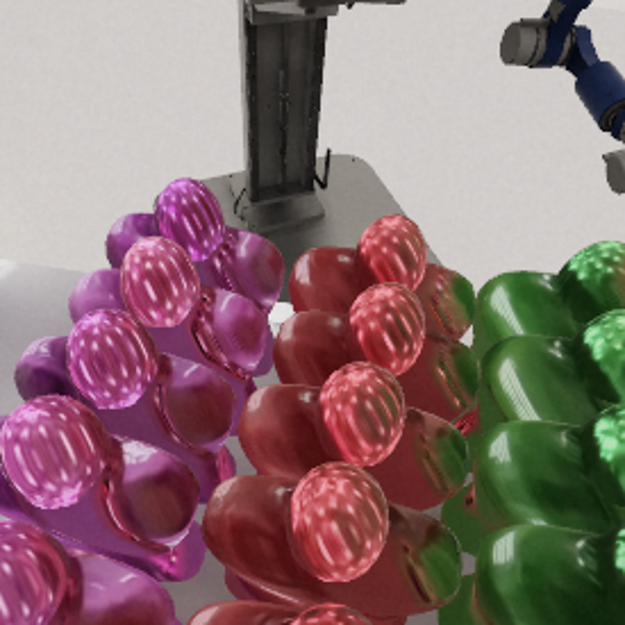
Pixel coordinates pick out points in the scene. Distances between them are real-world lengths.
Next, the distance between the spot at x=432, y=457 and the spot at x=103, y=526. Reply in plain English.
A string stretched from the spot at x=432, y=457 to the spot at x=103, y=526 would measure 9.5cm.
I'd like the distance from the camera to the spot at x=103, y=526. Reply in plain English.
Measured from the camera, the spot at x=103, y=526 is 15.1cm away.
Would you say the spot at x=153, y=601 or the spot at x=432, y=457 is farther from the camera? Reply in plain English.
Between the spot at x=153, y=601 and the spot at x=432, y=457, the object deeper in the scene is the spot at x=432, y=457.
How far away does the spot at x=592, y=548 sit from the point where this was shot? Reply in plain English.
Measured from the camera, the spot at x=592, y=548 is 14.5cm away.
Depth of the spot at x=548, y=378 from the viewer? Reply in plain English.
The photo places the spot at x=548, y=378 at a depth of 18.2cm.
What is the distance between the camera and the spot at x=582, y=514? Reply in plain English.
The photo places the spot at x=582, y=514 at a depth of 16.6cm.
